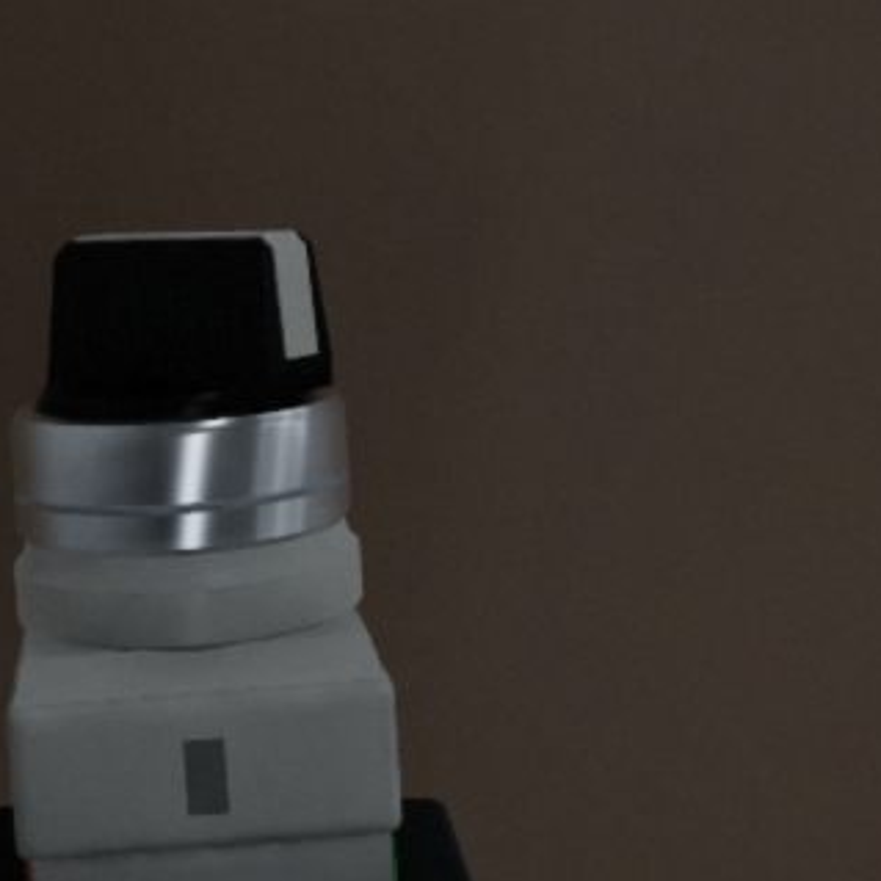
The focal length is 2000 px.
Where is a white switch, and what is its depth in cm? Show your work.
Position in the image: (150, 570)
Edges: (19, 615), (355, 610)
Size in the image = sqrt((355 - 19)**2 + (615 - 610)**2) = 336 px
Real size ~ 2.8 cm
Distance = focal length * real size / size in the image = 2000 * 2.8 / 336 = 16.7 cm
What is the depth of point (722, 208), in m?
0.34
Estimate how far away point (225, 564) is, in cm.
15.8
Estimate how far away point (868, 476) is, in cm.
32.7
